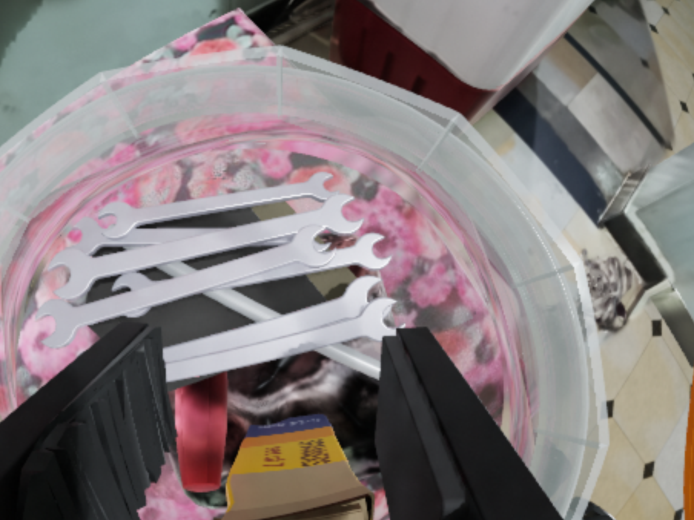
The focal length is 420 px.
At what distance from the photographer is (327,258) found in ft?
0.389

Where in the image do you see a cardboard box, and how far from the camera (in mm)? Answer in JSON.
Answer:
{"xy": [286, 493], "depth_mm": 93}

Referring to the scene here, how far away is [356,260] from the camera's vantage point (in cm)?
12.3

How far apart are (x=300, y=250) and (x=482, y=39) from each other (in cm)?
61.1

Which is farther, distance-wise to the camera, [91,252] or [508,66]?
[508,66]

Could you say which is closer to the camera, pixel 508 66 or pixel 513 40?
pixel 513 40

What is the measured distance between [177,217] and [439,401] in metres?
0.094

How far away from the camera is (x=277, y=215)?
0.128 m

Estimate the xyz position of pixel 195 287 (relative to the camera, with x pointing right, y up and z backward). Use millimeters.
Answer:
(-42, -8, -110)

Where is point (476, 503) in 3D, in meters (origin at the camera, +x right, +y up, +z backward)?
(0.013, -0.025, -0.036)

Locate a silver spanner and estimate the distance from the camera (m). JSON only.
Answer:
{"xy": [324, 310], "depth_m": 0.115}

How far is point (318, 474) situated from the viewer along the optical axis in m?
0.103

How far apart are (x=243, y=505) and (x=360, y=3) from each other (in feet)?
2.825

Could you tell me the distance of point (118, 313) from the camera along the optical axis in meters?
0.103

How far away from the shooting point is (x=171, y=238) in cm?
11.5

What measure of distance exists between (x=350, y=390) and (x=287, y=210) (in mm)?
99

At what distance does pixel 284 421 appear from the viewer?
7.08 inches

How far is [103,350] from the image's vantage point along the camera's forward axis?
64 mm

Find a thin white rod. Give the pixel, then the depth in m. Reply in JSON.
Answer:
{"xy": [231, 299], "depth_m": 0.115}
